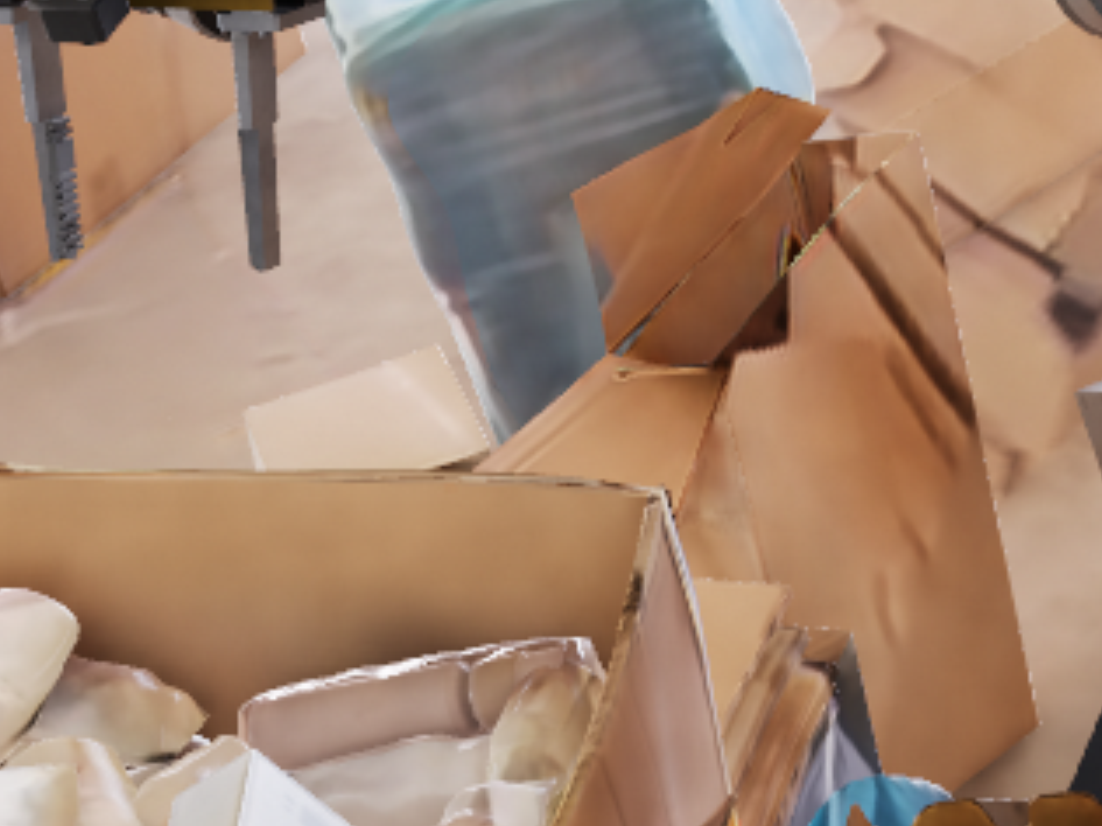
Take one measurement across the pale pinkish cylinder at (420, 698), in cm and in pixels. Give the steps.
Real size ≈ 3.6 cm
Edge pixels: (413, 658), (428, 741)
Size in pixels = √((428 − 413)² + (741 − 658)²) = 84 px
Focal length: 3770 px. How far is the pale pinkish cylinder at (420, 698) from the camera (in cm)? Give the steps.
Depth = focal length × real size / size in pixels = 3770 × 3.6 / 84 = 161.6 cm
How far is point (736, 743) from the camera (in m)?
1.972
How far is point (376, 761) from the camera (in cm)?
156.1
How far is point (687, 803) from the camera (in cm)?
151.6
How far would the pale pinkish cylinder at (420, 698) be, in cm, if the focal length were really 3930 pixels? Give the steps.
Depth = focal length × real size / size in pixels = 3930 × 3.6 / 84 = 168.4 cm
